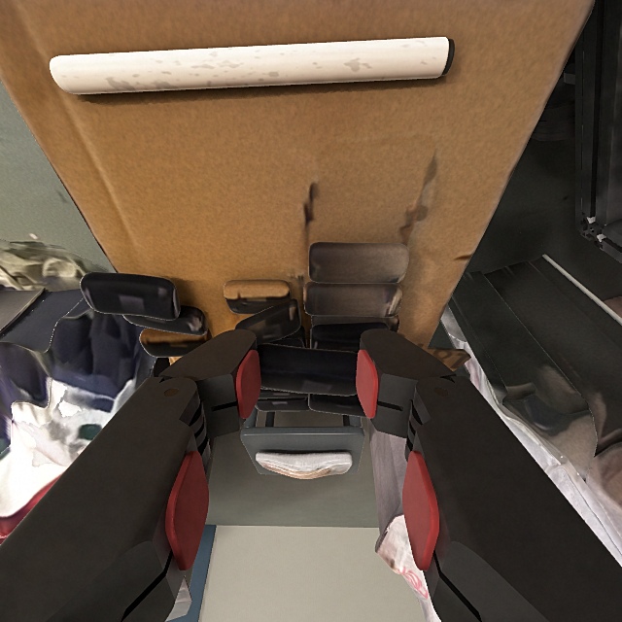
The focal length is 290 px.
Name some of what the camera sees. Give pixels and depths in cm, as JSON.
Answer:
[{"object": "black rounded block", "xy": [273, 364], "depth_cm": 17.6}, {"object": "brownish-grey rounded block", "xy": [379, 303], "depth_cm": 26.9}, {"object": "white tube", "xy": [234, 69], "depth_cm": 16.0}]

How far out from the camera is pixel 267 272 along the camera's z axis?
0.28 metres

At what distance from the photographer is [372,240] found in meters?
0.25

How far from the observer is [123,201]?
0.23m

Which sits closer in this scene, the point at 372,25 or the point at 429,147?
the point at 372,25

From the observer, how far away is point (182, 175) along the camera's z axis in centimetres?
21.2

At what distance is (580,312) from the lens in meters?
0.54

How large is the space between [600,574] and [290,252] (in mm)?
240

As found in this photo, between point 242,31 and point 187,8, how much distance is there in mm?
29

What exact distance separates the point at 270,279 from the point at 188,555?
0.21 metres

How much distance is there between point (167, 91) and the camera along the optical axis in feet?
0.58

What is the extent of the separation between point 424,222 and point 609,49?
0.20 metres

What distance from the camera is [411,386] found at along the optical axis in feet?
0.45

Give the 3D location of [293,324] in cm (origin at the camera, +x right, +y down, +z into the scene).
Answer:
(-1.7, 1.3, 28.5)

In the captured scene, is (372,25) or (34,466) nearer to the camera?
(372,25)

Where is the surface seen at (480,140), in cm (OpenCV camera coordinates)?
(11.5, -11.5, 19.5)

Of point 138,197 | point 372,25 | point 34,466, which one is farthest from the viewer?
point 34,466

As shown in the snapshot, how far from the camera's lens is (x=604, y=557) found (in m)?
0.07
